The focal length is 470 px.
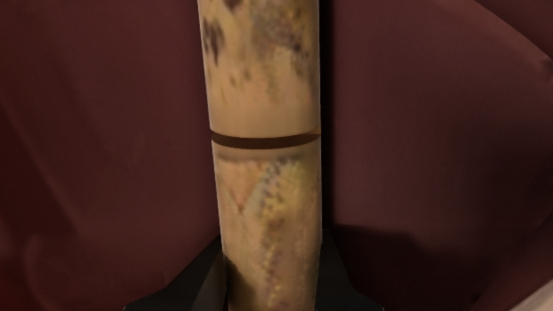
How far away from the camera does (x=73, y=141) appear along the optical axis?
0.401 feet

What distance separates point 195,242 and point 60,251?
36 millimetres

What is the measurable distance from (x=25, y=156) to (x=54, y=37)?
0.100 ft

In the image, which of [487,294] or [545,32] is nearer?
[545,32]

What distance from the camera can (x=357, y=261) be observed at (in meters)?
0.12

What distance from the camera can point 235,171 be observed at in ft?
0.32

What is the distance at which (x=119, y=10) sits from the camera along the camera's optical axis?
112 millimetres

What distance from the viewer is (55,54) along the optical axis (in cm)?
11.6

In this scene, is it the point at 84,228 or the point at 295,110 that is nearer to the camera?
the point at 295,110

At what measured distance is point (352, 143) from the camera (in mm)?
113

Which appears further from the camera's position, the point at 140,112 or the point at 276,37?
the point at 140,112

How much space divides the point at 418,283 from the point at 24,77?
0.357ft

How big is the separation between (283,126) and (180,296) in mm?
38

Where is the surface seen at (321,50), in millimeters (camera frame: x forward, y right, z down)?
(108, 11, -24)

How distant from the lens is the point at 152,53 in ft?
0.37

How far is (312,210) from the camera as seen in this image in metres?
0.10

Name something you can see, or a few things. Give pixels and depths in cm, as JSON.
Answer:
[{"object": "light wooden dowel", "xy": [249, 108], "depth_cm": 9.1}]

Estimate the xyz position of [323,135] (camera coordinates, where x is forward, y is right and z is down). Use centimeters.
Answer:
(11.4, 1.2, -0.5)
